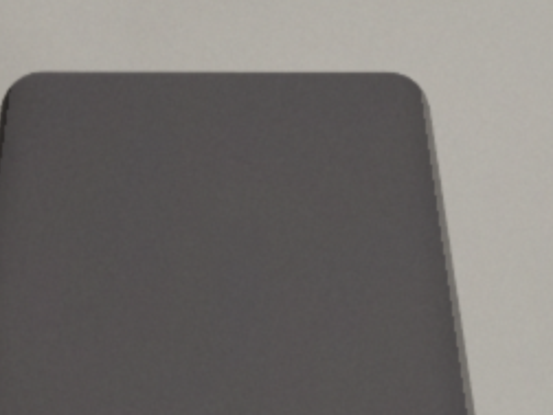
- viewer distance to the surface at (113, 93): 0.20 m
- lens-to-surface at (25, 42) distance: 0.36 m
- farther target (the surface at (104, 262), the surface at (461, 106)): The surface at (461, 106)
